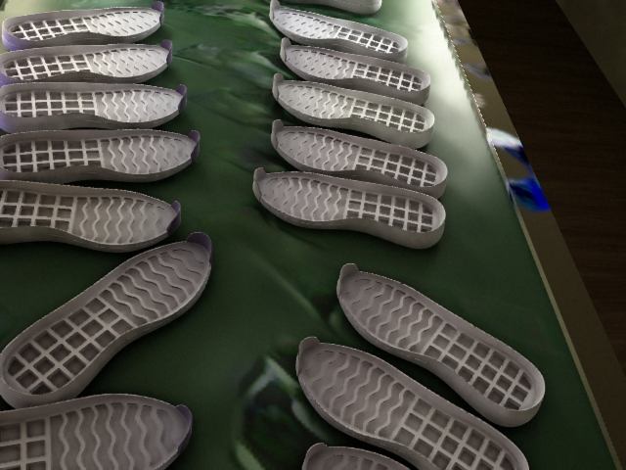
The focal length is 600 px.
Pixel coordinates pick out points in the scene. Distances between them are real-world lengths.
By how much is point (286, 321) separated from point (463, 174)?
339mm

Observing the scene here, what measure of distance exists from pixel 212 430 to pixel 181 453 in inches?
1.26

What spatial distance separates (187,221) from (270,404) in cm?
23.1

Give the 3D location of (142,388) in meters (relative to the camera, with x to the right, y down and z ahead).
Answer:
(-0.150, 0.135, 0.531)

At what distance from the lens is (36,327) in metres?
0.532

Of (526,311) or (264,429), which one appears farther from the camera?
(526,311)

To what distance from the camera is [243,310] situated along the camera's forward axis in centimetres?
60.1

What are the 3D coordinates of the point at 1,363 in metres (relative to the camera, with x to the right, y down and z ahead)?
(-0.260, 0.107, 0.504)

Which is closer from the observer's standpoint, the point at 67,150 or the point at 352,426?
the point at 352,426

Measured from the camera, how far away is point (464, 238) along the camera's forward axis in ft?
2.353

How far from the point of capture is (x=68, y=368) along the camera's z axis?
52.2 centimetres

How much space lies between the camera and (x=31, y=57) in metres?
0.784

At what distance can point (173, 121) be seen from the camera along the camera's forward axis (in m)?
0.770

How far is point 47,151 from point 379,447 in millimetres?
477

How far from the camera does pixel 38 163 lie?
0.665 metres

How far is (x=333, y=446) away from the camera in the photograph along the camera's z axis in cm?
52.5

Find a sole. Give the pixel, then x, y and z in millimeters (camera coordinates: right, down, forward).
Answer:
(381, 309), at (71, 77, 620)

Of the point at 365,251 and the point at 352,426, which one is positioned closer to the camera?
the point at 352,426
